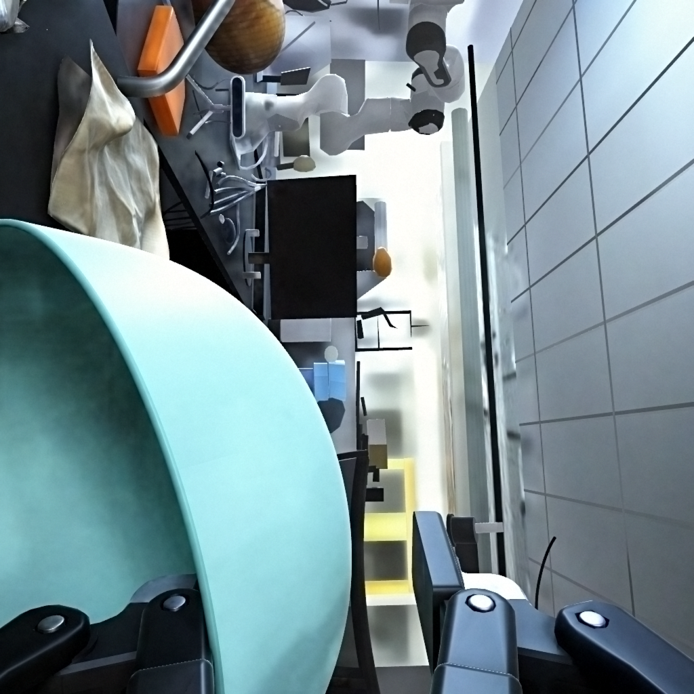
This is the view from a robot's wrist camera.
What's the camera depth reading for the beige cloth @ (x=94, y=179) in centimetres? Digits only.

31.0

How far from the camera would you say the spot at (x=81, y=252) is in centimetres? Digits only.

11.4

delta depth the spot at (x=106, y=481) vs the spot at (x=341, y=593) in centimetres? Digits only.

10.4

